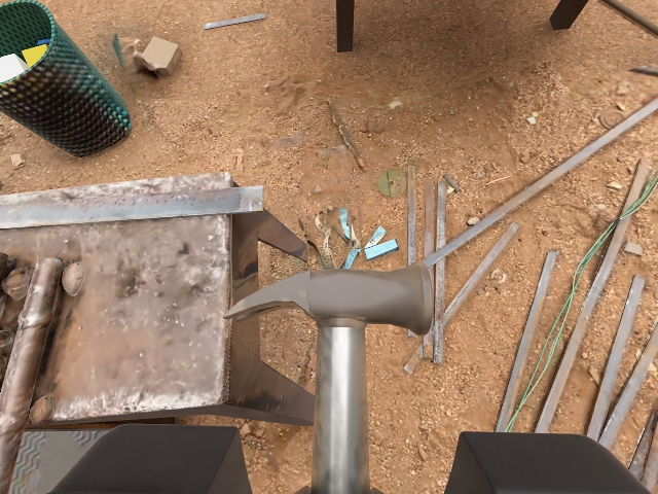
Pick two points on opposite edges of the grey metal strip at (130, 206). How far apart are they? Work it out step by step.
Physical size ≈ 1.9 cm
Edge pixels: (130, 195), (132, 221)
Apparent size = √((132 − 130)² + (221 − 195)²) = 26 px
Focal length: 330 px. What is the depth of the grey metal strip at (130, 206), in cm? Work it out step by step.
Depth = focal length × physical size / apparent size = 330 × 1.9 / 26 = 24.1 cm
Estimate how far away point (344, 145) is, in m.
0.751
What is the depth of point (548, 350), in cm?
59.7
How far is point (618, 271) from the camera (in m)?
0.626
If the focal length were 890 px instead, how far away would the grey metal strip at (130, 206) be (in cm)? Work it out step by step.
Depth = focal length × physical size / apparent size = 890 × 1.9 / 26 = 65.0 cm
